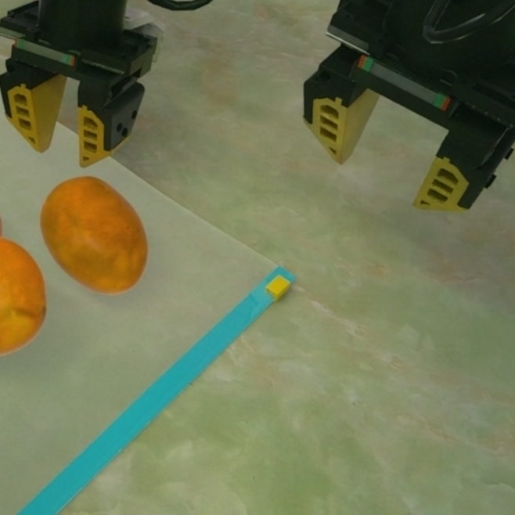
Tell me how wide the orange oval produce located at [92, 227] is. In cm, please. Reply in plain English. -> It measures about 8.3cm.
Need depth of the orange oval produce located at [92, 227] from the camera. In cm, please. Reply in plain English. -> The camera is 46.2cm from the orange oval produce located at [92, 227].
